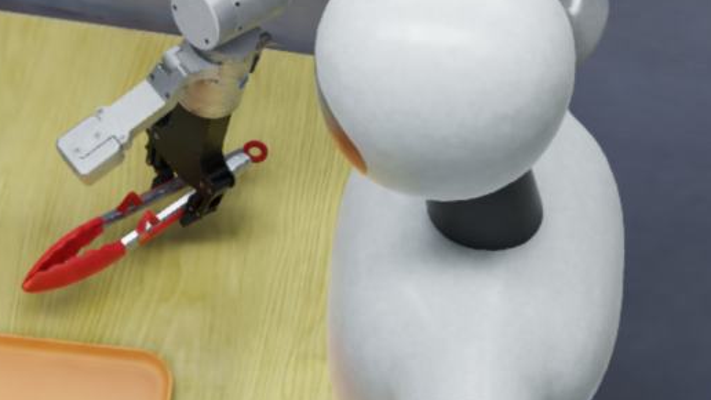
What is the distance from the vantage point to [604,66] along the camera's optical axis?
12.482ft

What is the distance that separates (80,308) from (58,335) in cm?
3.3

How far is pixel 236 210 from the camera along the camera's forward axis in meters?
3.723

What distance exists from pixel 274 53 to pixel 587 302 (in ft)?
2.563

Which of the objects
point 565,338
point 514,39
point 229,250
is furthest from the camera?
point 229,250

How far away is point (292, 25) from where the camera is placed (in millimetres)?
3816

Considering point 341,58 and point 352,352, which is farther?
point 352,352

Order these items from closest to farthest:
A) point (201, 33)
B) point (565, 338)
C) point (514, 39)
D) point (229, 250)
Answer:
point (514, 39), point (565, 338), point (201, 33), point (229, 250)

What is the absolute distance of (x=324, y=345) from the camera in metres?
3.656

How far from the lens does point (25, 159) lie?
12.268 ft

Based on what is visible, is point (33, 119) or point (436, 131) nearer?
point (436, 131)

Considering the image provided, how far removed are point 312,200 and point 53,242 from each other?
228 millimetres

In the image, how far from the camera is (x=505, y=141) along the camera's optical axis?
289.4cm

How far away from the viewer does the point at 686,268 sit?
4.053 meters

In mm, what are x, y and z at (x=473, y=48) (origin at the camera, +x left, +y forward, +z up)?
(-78, 2856, 100)

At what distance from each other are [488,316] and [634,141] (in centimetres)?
85.2

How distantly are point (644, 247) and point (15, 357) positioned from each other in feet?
2.260

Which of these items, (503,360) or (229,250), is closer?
(503,360)

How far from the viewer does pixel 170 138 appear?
360.0 cm

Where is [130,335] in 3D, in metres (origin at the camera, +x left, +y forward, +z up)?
(0.191, 3.651, -0.115)

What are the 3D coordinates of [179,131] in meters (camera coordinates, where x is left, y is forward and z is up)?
(0.146, 3.584, 0.057)

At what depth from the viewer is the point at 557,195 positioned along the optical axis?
312.2cm

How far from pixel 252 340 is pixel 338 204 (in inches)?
6.14
